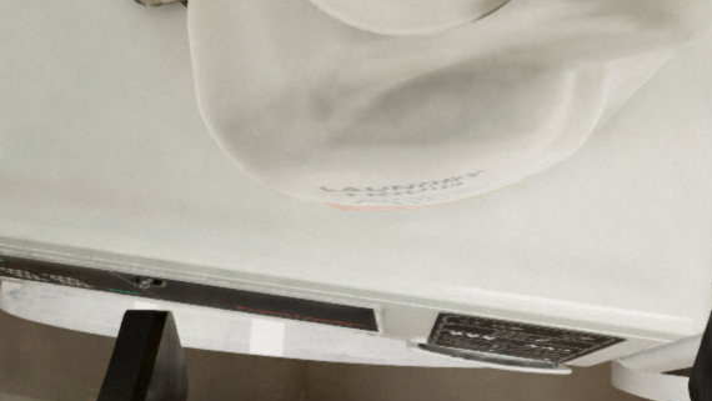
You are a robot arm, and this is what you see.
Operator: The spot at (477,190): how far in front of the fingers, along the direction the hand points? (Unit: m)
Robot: 0.184 m
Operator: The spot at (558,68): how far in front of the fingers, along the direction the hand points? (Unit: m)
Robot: 0.107 m
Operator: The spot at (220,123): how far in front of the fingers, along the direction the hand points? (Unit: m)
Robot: 0.123 m
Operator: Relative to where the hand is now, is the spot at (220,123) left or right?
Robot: left
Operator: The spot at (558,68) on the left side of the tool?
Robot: no
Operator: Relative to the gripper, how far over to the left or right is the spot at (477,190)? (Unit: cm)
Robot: right by 2.7 cm
